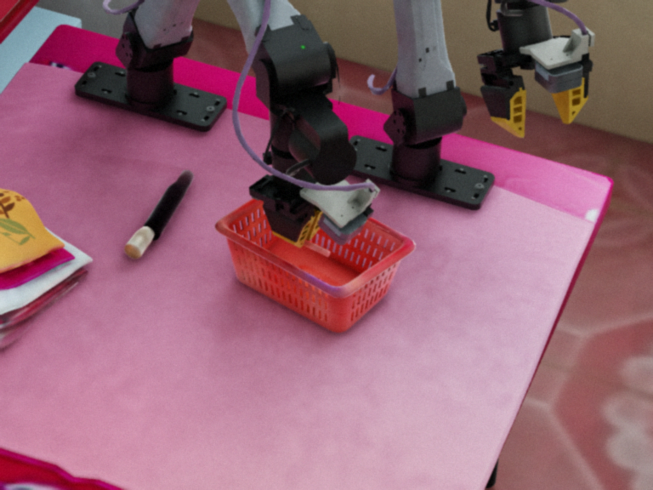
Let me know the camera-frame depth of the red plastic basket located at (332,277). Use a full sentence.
The red plastic basket located at (332,277) lies at roughly 2.74 meters from the camera.
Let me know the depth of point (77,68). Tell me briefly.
Point (77,68) lies at roughly 3.04 meters from the camera.
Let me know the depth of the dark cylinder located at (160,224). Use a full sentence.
The dark cylinder located at (160,224) lies at roughly 2.77 meters from the camera.
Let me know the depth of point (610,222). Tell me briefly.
Point (610,222) lies at roughly 3.66 meters from the camera.
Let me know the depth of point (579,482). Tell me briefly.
Point (579,482) lies at roughly 3.22 meters from the camera.
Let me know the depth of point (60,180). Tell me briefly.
Point (60,180) lies at roughly 2.86 meters from the camera.
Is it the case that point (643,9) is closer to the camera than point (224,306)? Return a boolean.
false
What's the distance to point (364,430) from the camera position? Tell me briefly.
The camera is separated from point (364,430) by 2.55 meters.
